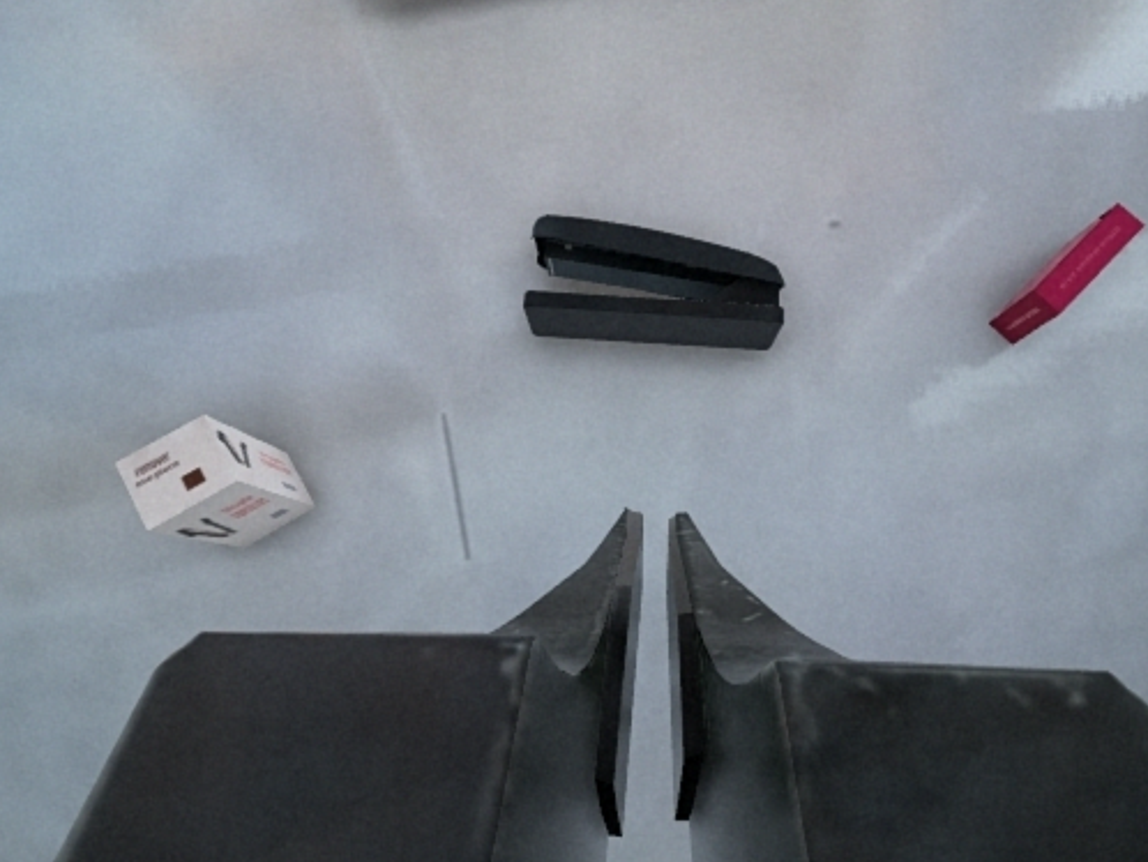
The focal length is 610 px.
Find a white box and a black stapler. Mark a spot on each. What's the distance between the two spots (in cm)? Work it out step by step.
White box: at (199, 482), depth ~ 23.0 cm
Black stapler: at (713, 307), depth ~ 27.7 cm
Gap in the image plane ~ 21.6 cm
Depth gap = 27.7 - 23.0 = 4.7 cm
Straight-line distance = sqrt(gap in the image plane**2 + depth gap**2) = sqrt(21.6**2 + 4.7**2) = 22.1 cm
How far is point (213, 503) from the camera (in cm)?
23.5
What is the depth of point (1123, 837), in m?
0.028
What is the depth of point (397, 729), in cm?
3.1
